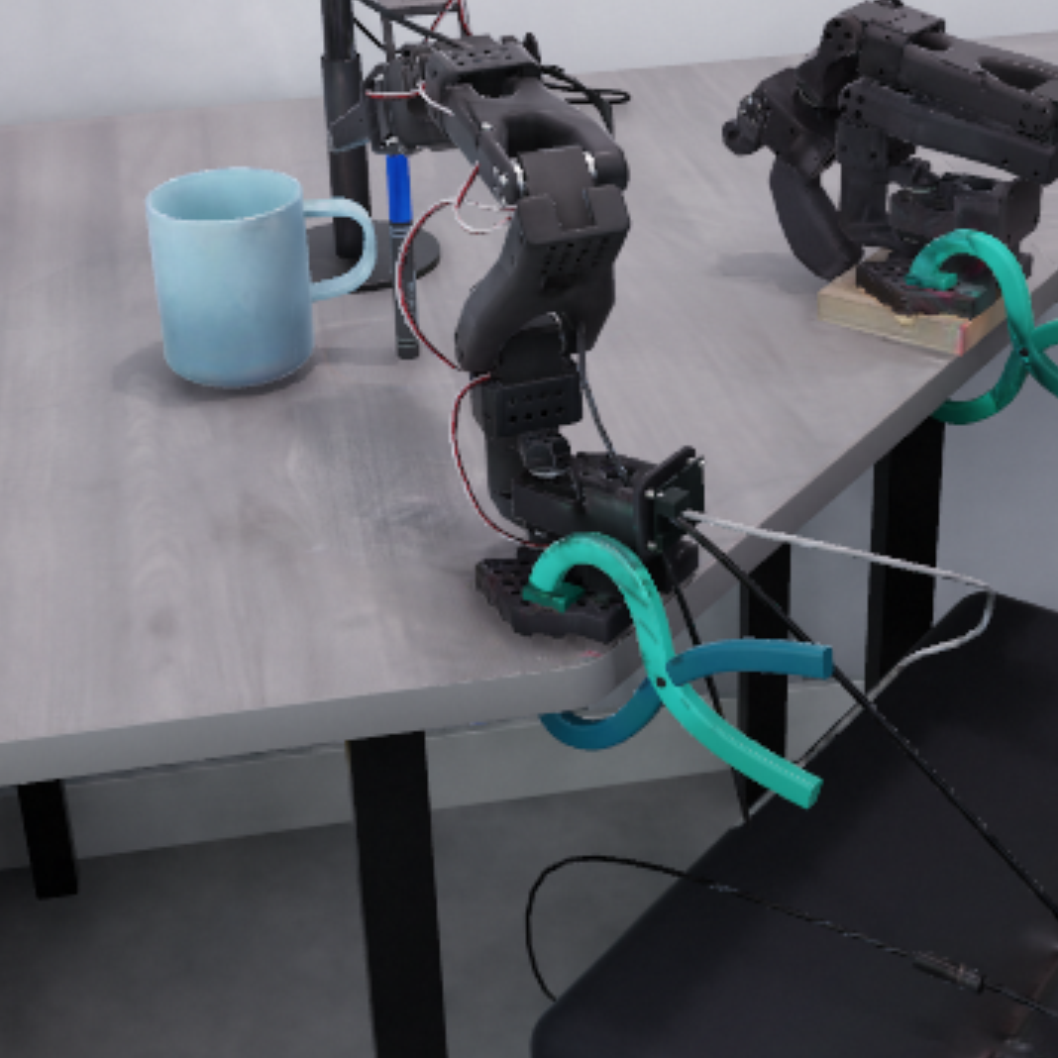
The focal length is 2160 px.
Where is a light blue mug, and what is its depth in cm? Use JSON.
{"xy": [230, 260], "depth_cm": 126.0}
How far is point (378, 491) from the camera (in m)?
1.191
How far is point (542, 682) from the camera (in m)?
1.029
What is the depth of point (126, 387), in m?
1.322
